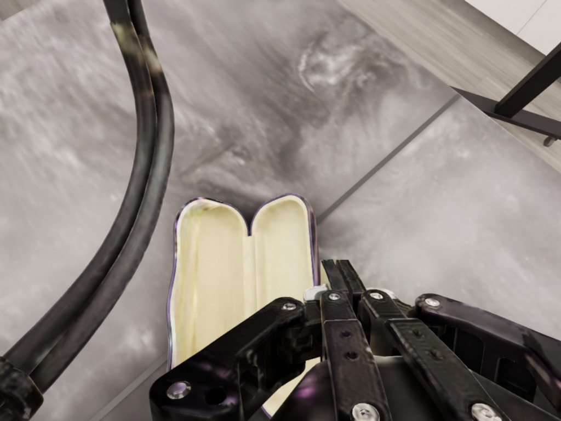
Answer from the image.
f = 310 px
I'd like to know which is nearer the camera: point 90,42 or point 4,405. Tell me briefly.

Point 4,405.

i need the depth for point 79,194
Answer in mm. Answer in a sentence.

Point 79,194 sits about 270 millimetres away.

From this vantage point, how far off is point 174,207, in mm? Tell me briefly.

Looks like 267 millimetres.

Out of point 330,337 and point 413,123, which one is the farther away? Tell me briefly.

Probably point 413,123.

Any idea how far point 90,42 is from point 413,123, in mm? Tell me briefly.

Just about 342 millimetres.

